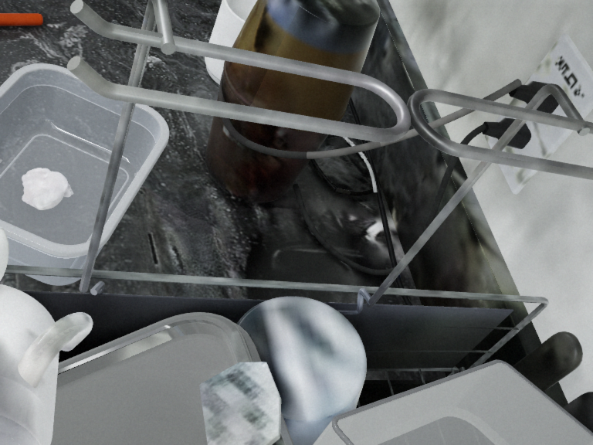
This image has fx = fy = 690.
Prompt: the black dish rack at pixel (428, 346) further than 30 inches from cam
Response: nope

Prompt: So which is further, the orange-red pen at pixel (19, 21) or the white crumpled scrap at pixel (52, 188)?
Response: the orange-red pen

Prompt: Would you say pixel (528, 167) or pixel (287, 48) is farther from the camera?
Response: pixel (287, 48)

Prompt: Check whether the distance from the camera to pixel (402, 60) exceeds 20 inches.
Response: yep

